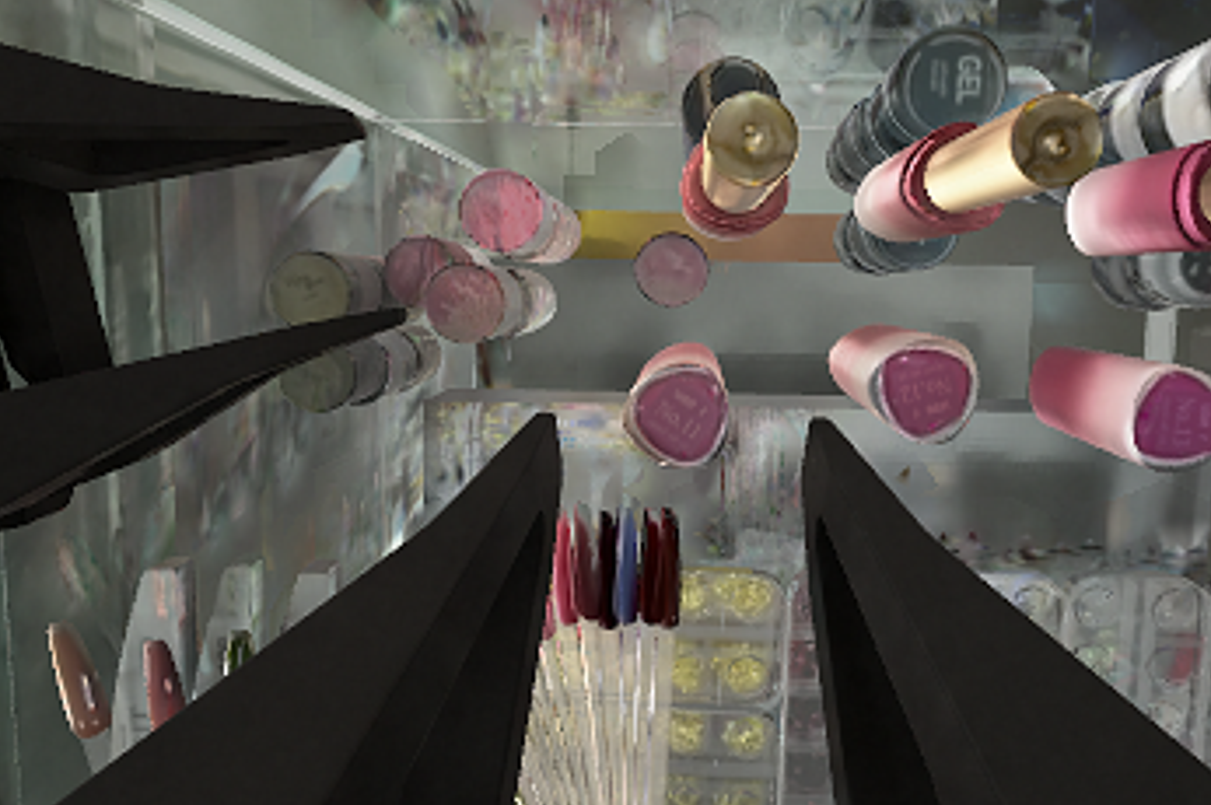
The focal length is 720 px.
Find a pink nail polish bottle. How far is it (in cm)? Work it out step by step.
Location: (880, 208)
Endpoints: (907, 147), (938, 237)
Size in the image = √((938 - 907)² + (237 - 147)²) = 95 px
Actual size ≈ 2.2 cm
Distance from the camera = focal length × actual size / size in the image = 720 × 2.2 / 95 = 16.7 cm
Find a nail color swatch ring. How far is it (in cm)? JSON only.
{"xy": [603, 750], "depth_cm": 21.9}
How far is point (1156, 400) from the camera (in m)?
0.163
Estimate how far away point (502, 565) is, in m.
0.085
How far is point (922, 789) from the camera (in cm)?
8.9
